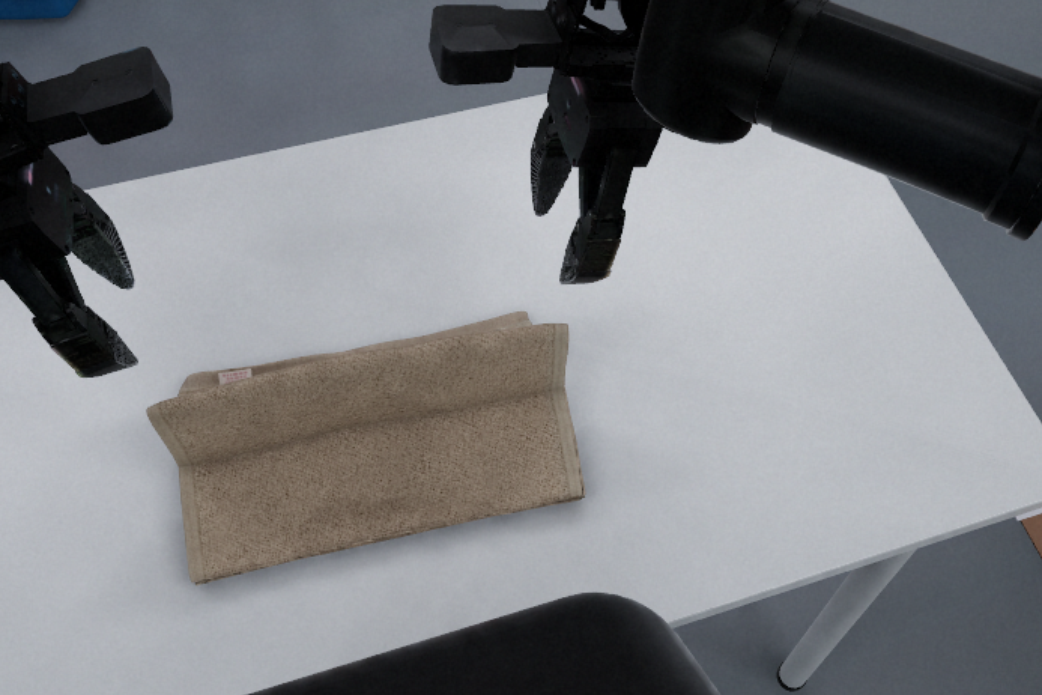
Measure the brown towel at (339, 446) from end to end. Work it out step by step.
Actual size ≈ 33.3 cm
Opposite edges: (179, 483), (566, 396)
Size in the image = √((566 - 179)² + (483 - 396)²) = 397 px
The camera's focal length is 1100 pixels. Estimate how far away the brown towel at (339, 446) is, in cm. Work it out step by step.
Depth = focal length · actual size / size in the image = 1100 · 33.3 / 397 = 92.3 cm
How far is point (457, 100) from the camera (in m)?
2.303
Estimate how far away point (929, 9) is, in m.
2.519
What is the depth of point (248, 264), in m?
1.087
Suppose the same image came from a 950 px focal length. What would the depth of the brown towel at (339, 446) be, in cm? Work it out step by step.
Depth = focal length · actual size / size in the image = 950 · 33.3 / 397 = 79.7 cm
